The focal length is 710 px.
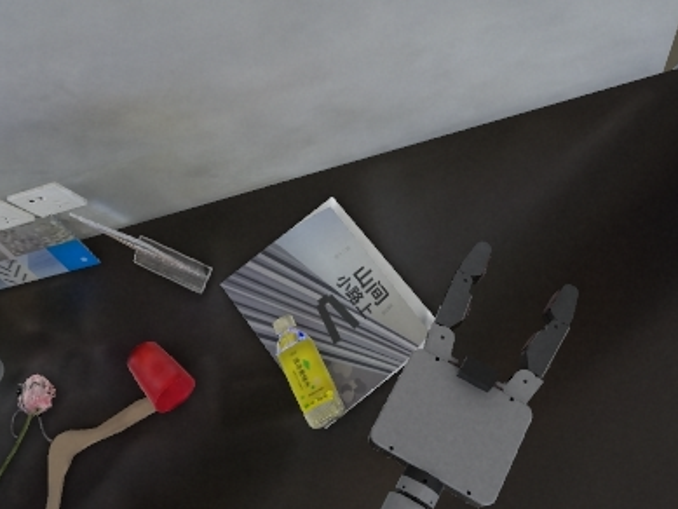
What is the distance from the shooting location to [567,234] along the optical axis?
1.070 meters

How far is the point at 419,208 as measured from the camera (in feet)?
3.736

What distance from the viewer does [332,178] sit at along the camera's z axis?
119.1 centimetres

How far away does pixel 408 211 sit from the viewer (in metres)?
1.142

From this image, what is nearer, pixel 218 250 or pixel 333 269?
pixel 333 269

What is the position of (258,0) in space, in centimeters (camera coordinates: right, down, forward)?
(-8.7, -27.3, 76.6)

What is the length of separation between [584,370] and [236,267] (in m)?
0.564

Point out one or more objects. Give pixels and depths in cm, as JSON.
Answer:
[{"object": "display stand", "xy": [162, 265], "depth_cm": 122.5}, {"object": "red cup", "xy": [164, 393], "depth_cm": 115.8}, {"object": "yellow bottle", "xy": [319, 401], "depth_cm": 103.7}]

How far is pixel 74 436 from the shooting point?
1.180 m

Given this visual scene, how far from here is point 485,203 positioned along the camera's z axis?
1114 millimetres

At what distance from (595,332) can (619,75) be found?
1.260ft

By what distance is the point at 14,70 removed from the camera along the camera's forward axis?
0.797 metres

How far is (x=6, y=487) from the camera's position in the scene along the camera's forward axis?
1198 millimetres

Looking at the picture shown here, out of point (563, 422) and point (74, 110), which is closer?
point (74, 110)

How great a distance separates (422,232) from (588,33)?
0.366 metres

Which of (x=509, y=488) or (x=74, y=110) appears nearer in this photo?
(x=74, y=110)

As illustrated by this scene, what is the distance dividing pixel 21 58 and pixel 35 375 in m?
0.628

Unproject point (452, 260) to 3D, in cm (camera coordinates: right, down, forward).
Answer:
(17.3, 0.9, 110.3)
